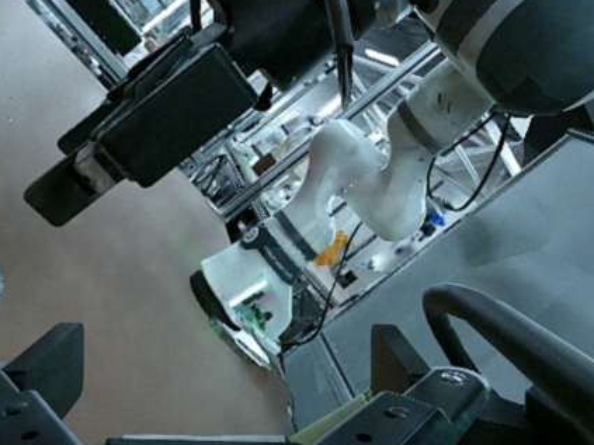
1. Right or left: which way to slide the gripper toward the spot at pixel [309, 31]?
In this image, the spot at pixel [309, 31] sits on the gripper's right.
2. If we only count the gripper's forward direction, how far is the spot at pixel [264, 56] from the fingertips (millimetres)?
Projected onto the approach axis, the distance from the fingertips to the spot at pixel [264, 56] comes to 62 mm.
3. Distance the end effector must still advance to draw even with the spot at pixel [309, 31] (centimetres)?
The approach-axis offset between the TCP and the spot at pixel [309, 31] is 6.5 cm.
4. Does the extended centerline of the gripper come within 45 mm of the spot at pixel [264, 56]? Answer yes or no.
No
